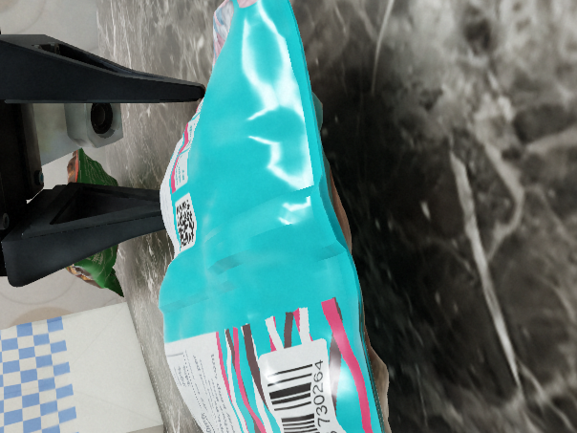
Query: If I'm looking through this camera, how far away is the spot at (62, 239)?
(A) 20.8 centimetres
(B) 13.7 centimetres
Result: (A)
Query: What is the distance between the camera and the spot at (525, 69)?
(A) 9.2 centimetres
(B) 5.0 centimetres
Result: (A)
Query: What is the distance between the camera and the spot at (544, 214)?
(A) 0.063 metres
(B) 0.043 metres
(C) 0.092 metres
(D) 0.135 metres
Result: (C)
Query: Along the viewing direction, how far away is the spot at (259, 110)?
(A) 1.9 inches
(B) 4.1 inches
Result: (B)
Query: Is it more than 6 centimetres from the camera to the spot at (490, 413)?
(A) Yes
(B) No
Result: (A)
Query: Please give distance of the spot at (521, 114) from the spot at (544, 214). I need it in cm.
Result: 1.7 centimetres
